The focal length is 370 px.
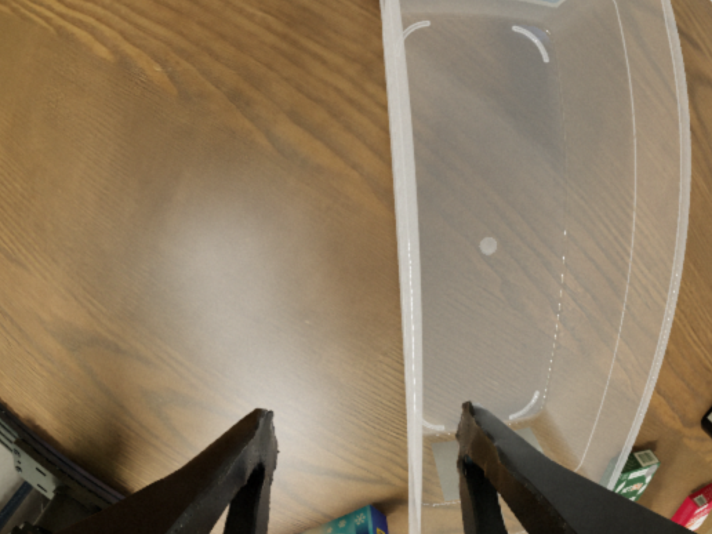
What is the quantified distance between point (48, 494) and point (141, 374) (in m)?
0.254

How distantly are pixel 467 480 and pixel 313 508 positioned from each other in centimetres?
27.9

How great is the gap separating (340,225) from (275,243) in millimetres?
41

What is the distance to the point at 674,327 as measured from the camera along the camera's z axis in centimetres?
24.4

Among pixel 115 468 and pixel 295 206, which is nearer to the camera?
pixel 295 206

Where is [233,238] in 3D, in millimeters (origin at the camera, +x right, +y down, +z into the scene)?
(-76, -18, 224)

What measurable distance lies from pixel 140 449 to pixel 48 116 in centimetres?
29.4

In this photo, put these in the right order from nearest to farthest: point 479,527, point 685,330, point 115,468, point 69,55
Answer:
point 479,527 → point 69,55 → point 685,330 → point 115,468

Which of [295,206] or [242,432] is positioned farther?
[295,206]

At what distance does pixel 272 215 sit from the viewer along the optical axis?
220mm

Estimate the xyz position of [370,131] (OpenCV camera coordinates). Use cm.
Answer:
(0.8, -7.9, 20.7)

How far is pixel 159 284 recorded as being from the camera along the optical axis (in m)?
0.232

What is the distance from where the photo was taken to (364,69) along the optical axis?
0.197m

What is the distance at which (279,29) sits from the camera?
189 mm

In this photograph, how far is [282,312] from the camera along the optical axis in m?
0.237

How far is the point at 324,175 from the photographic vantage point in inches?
8.43

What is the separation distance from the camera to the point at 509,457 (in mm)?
59
